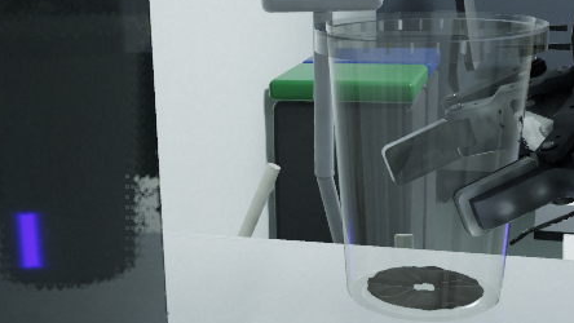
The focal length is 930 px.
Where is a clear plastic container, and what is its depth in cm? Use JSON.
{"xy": [397, 216], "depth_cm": 40.7}
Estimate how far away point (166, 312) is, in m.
0.387
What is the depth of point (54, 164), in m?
0.289
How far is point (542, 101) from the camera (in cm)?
45.4
